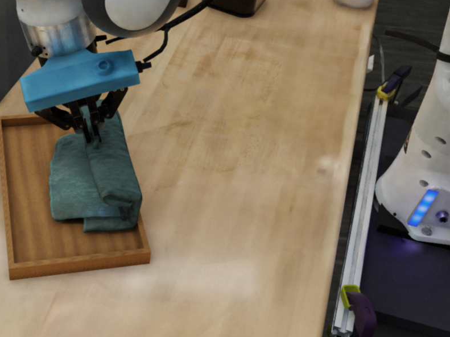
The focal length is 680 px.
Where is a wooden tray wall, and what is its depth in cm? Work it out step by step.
Location: (118, 258)
Edges: (8, 270), (144, 254)
Size in the image = √((144 − 8)² + (270 − 254)²) = 137 px
True size ≈ 18.2 cm
Depth = focal length × true size ÷ size in the image = 680 × 18.2 ÷ 137 = 90.3 cm
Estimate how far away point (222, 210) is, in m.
1.03
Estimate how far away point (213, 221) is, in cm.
101.1
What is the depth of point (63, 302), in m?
0.89
